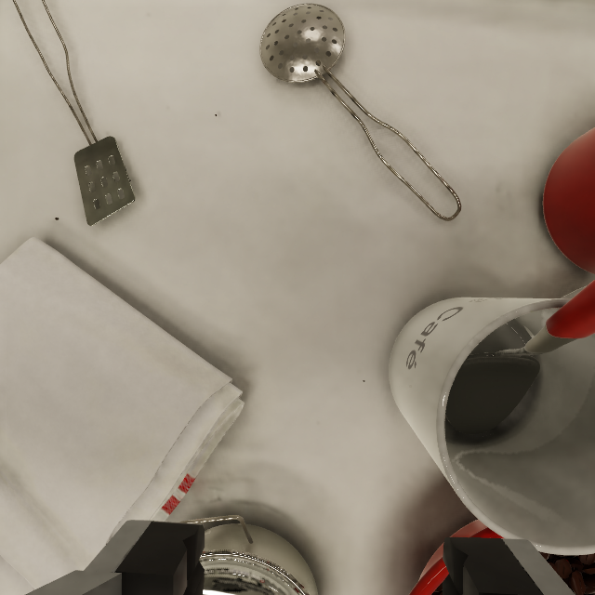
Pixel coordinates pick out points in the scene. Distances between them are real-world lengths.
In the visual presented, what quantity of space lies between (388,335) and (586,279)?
0.11 metres

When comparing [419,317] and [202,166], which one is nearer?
[419,317]

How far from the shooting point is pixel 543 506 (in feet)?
0.50

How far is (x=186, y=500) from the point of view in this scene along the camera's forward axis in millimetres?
232

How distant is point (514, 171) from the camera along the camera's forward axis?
22.0 cm

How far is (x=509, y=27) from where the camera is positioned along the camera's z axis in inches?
8.65

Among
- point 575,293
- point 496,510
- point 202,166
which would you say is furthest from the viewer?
point 202,166

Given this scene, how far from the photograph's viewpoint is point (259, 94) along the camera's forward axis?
227 millimetres

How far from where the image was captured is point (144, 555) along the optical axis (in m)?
0.07

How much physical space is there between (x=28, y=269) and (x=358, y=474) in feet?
0.69

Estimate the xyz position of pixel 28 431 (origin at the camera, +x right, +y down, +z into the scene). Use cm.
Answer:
(-13.8, 6.9, 21.0)

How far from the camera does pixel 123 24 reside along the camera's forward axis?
230 mm

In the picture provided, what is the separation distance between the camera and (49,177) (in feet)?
0.77

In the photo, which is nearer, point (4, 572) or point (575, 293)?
point (575, 293)

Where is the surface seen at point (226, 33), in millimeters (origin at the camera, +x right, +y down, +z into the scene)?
(-40, -147, 227)

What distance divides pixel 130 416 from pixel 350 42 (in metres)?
0.23

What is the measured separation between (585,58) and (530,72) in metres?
0.03
